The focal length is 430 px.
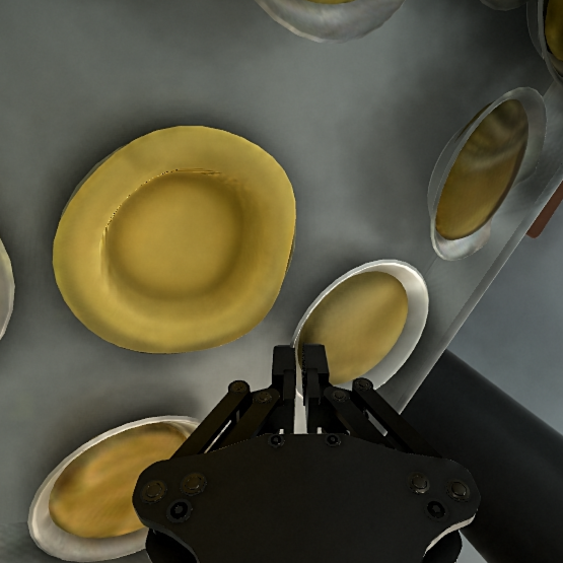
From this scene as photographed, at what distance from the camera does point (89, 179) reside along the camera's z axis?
10.9 centimetres

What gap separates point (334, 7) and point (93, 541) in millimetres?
211

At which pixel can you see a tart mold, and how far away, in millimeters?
(458,225), 183 millimeters

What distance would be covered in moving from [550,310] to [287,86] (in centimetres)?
107.8

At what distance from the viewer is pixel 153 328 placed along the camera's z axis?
139 mm

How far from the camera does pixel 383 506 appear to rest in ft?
0.35

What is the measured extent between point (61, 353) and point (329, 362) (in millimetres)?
105

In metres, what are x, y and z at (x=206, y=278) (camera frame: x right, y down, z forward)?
(-0.027, -0.001, 0.155)

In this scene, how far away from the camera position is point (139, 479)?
4.50 inches

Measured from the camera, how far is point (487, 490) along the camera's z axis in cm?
34.9

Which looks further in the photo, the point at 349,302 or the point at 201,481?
the point at 349,302

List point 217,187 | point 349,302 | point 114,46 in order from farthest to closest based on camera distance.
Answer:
point 349,302, point 217,187, point 114,46

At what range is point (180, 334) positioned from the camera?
143 mm

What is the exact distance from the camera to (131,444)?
0.526 feet

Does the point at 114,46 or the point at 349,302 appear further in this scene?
the point at 349,302

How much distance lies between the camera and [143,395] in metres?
0.17

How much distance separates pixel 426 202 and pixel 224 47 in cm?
11.4

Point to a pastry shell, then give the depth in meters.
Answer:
(144, 249), 0.139 meters

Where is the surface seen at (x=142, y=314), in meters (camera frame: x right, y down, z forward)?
(-0.045, 0.011, 0.138)
